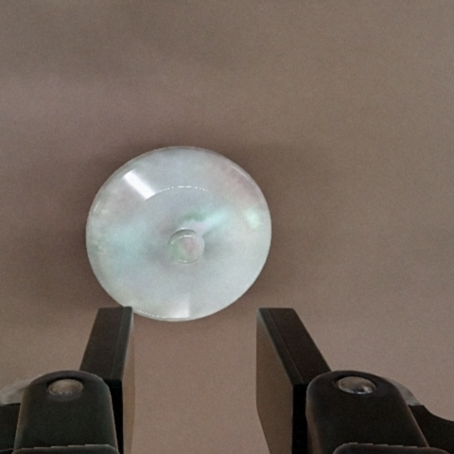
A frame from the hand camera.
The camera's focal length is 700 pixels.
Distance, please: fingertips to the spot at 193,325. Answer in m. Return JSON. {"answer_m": 0.095}
